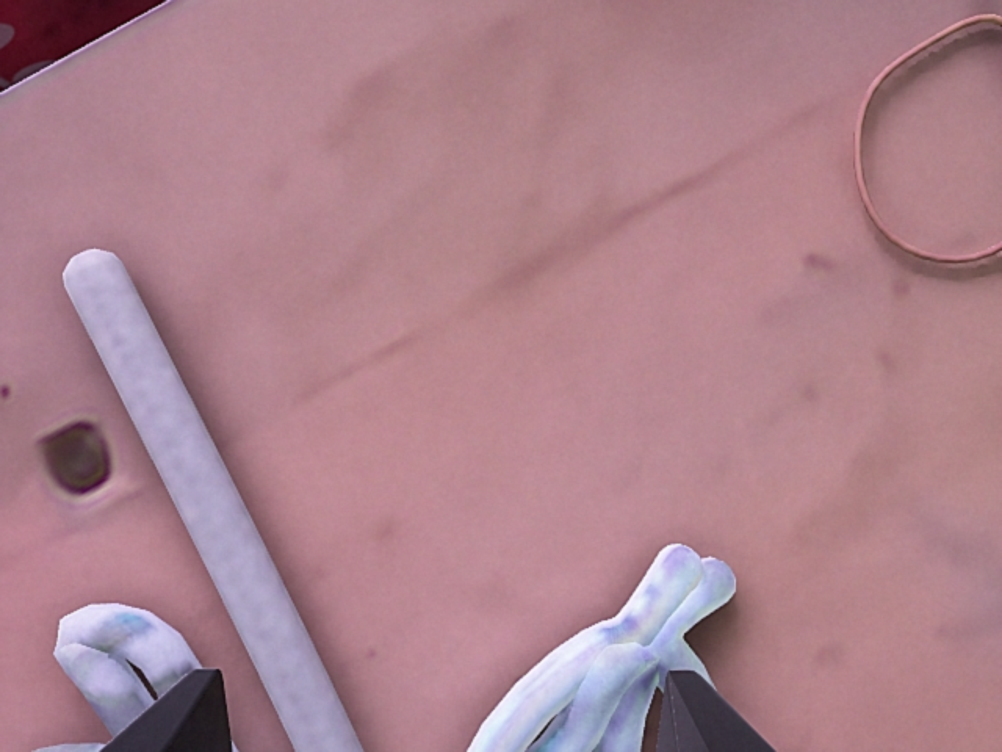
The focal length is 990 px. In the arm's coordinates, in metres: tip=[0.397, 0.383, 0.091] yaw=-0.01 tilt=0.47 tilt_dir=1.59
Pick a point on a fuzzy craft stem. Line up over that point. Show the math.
Fuzzy craft stem: at (136, 357)
Going straight down, the gripper lands at: (452, 653)
Gap right in the picture ≈ -0.039 m
Gap up in the picture ≈ 0.039 m
Picture right, in the arm's axes = (cos(yaw), sin(yaw)) = (cos(-0.01), sin(-0.01)) = (1.000, -0.010)
Picture up, in the arm's axes = (-sin(yaw), cos(yaw)) = (0.010, 1.000)
Move = gap right * picture right + gap up * picture up = -0.039 * (1.000, -0.010) + 0.039 * (0.010, 1.000) = (-0.039, 0.039) m
Goal = tip + move = (0.397, 0.383) + (-0.039, 0.039) = (0.358, 0.422) m
Length of the move = sqrt((-0.039)^2 + 0.039^2) = 0.055 m
Lined up already (within 0.02 m)? 0.055 >= 0.02, so no
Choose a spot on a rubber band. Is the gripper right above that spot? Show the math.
Rubber band: at (866, 201)
Going straight down, the gripper lands at: (452, 653)
Gap right in the picture ≈ 0.052 m
Gap up in the picture ≈ 0.061 m
Picture right, in the arm's axes = (cos(yaw), sin(yaw)) = (cos(-0.01), sin(-0.01)) = (1.000, -0.010)
Picture up, in the arm's axes = (-sin(yaw), cos(yaw)) = (0.010, 1.000)
Move = gap right * picture right + gap up * picture up = 0.052 * (1.000, -0.010) + 0.061 * (0.010, 1.000) = (0.053, 0.060) m
Goal = tip + move = (0.397, 0.383) + (0.053, 0.060) = (0.450, 0.443) m
Length of the move = sqrt(0.053^2 + 0.060^2) = 0.080 m
Lined up (within 0.02 m)? 0.080 >= 0.02, so no
